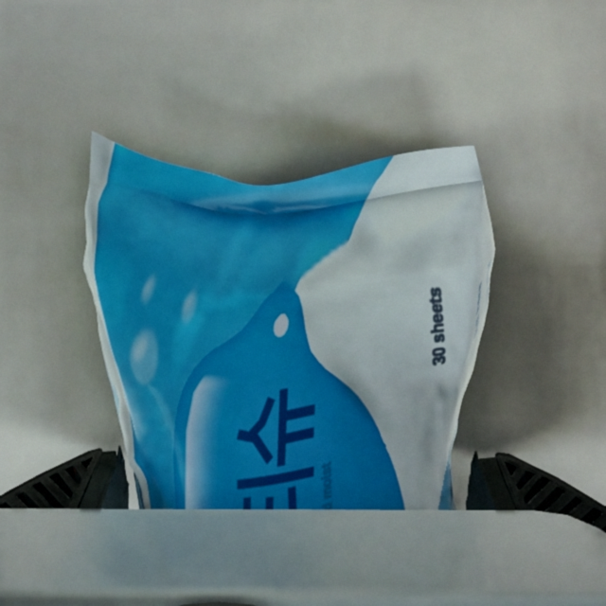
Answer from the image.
point (467,178) distance to camera (millimeters):
140
distance camera to point (373,66) (millimeters):
171
point (138,456) camera range (millimeters):
137
estimated depth of point (132,366) (millimeters):
127
point (8,249) depth (from camera) (millimeters):
177
point (49,117) z distance from camera (millimeters):
173
